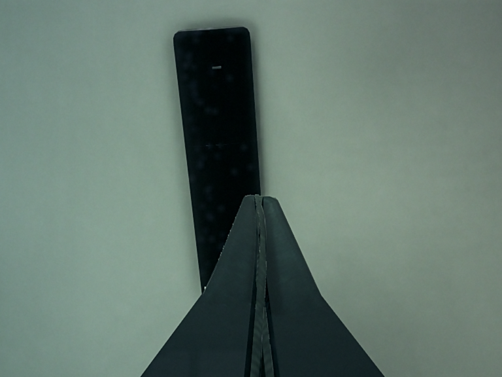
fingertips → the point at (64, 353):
20.8 centimetres
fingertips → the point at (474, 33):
18.5 centimetres
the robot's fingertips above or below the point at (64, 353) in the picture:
above
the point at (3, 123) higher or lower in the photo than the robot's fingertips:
higher
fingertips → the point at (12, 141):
17.2 centimetres
